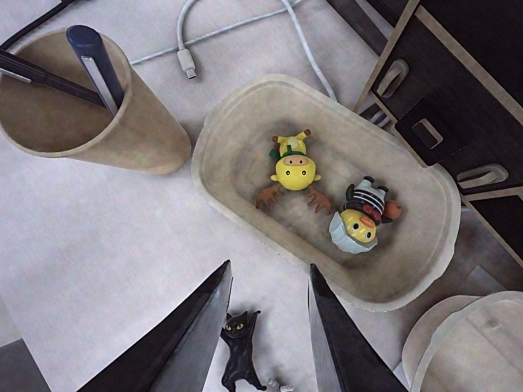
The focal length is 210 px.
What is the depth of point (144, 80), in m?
0.218
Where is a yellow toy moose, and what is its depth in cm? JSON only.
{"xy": [291, 154], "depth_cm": 17.9}
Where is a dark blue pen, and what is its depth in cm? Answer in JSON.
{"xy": [78, 36], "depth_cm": 8.2}
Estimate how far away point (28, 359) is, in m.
0.423
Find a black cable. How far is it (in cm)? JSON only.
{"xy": [45, 18], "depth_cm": 22.7}
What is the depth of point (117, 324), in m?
0.185
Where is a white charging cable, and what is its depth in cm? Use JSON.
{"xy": [185, 56], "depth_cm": 21.1}
